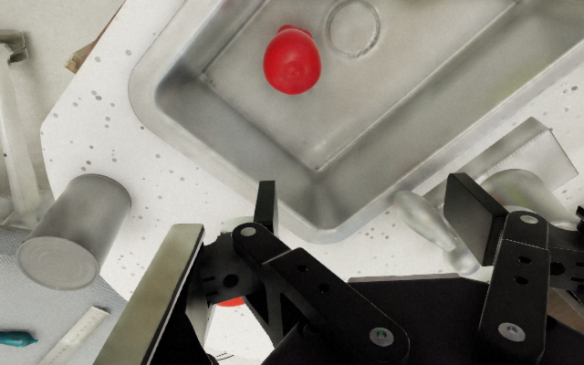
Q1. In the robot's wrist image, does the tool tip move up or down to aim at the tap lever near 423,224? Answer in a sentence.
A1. Move the hand down.

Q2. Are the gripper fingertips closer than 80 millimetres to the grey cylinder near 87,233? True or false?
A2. false

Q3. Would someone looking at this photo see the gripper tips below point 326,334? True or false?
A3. False.

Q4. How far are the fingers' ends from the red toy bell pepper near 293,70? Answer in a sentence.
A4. The fingertips are 98 millimetres from the red toy bell pepper near 293,70.

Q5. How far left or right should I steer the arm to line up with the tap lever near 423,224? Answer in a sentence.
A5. That's 53 millimetres right.

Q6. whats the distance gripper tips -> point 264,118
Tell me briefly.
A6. Around 148 millimetres to point 264,118.

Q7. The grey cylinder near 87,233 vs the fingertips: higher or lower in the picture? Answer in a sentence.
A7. The grey cylinder near 87,233 is lower in the picture.

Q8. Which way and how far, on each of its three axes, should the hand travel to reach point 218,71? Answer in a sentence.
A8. Move 86 millimetres left, 29 millimetres up and 131 millimetres forward.

